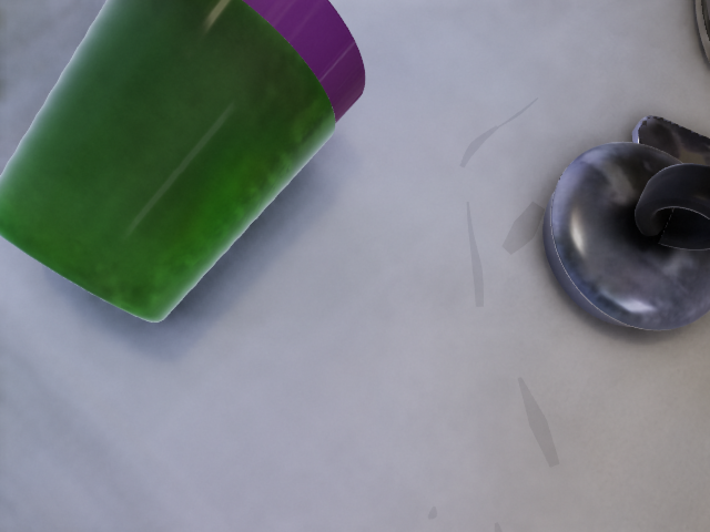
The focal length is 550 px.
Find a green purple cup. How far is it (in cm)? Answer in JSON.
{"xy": [115, 202], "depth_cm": 13.6}
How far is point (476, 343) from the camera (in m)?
0.202
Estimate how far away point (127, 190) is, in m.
0.137
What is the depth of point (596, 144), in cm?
23.5
